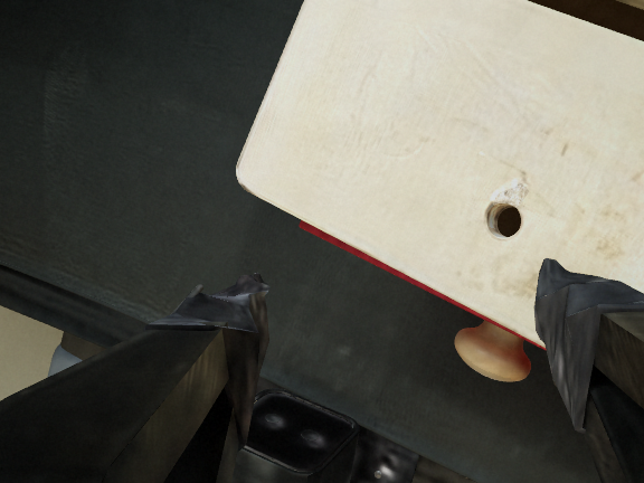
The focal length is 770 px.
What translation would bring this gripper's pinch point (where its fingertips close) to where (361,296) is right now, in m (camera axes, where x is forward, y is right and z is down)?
(0.168, 0.002, 0.014)

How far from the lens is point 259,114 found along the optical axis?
20.7 centimetres

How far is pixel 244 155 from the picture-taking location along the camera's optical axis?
209 mm

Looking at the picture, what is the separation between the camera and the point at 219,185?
0.342 meters

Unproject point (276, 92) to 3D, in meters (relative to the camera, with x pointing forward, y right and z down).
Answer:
(0.205, -0.012, -0.040)

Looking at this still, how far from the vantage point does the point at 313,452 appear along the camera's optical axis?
280mm

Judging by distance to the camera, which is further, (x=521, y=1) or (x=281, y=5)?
(x=281, y=5)

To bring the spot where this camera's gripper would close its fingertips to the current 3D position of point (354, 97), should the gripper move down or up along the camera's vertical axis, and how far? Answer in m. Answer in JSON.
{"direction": "up", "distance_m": 0.045}

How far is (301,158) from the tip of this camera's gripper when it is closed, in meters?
0.067

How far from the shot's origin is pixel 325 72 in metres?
0.199

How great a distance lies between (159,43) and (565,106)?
0.766 feet

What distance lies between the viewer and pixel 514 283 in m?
0.177

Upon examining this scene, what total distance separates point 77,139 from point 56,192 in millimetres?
29

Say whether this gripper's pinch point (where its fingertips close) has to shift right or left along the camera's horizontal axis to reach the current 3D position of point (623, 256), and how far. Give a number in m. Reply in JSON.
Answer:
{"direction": "right", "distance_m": 0.052}

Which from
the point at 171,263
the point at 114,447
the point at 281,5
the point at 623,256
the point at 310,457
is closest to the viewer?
the point at 114,447

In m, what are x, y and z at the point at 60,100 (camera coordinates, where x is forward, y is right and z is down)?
(0.382, -0.127, -0.069)

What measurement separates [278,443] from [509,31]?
0.563 ft

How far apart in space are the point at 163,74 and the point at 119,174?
0.170ft

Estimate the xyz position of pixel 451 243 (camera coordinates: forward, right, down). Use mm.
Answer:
(184, 31, 0)

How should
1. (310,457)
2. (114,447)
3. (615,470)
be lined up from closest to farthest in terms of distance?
1. (114,447)
2. (615,470)
3. (310,457)

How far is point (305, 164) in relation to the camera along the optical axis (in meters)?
0.201

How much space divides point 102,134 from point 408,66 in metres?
0.221

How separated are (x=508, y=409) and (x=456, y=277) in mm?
123

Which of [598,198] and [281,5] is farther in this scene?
[281,5]

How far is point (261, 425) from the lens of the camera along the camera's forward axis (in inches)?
11.49

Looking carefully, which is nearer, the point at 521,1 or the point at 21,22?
the point at 521,1

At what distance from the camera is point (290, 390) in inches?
12.75
